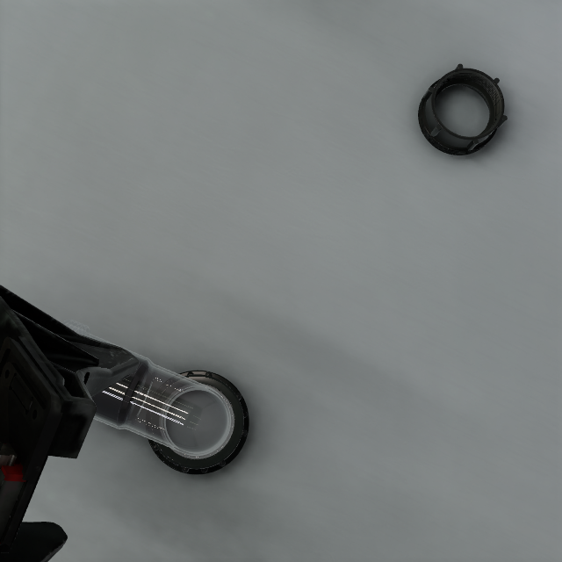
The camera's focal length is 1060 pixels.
Input: Distance of pixel (454, 232) from the lens?
A: 63.3 inches
B: 29.2 inches
Output: B: 29.2 inches
Input: I'd like to know which is nearer the camera: pixel (25, 380) or pixel (141, 38).
A: pixel (25, 380)
B: pixel (141, 38)
Output: A: pixel (25, 380)
Input: How far is pixel (522, 240) from where the picture was taken?
A: 64.5 inches
B: 29.3 inches
Output: B: 29.3 inches
Input: Depth reading at pixel (385, 465)?
A: 61.0 inches
B: 132.8 inches
C: 28.0 inches
Output: C: 28.0 inches
